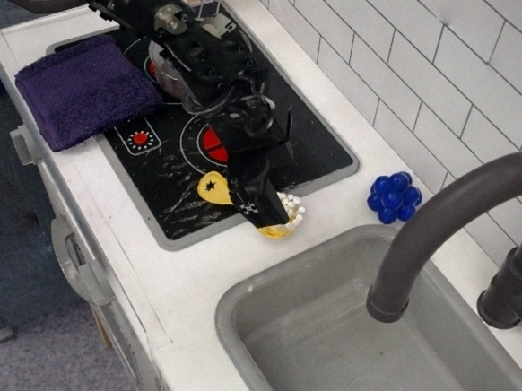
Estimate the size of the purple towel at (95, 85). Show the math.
True span ≈ 10.2 cm
Edge pixels: (33, 115), (134, 67)
Apparent span = √((134 - 33)² + (115 - 67)²) = 112 px
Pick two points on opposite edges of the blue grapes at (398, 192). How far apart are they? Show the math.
True span ≈ 4.2 cm
Edge pixels: (377, 214), (412, 179)
Apparent span = √((412 - 377)² + (214 - 179)²) = 49 px
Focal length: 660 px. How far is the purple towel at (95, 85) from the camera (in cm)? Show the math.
Distance from the camera = focal length · true span / apparent span = 660 · 10.2 / 112 = 60.1 cm
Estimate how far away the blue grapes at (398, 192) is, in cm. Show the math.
Distance from the camera = focal length · true span / apparent span = 660 · 4.2 / 49 = 56.6 cm
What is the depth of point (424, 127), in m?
0.560
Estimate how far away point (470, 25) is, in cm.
46.5
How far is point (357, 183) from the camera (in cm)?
59.0
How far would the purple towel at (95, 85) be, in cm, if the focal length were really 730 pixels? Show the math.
Distance from the camera = focal length · true span / apparent span = 730 · 10.2 / 112 = 66.5 cm
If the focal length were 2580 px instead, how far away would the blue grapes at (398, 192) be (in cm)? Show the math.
Distance from the camera = focal length · true span / apparent span = 2580 · 4.2 / 49 = 221.1 cm
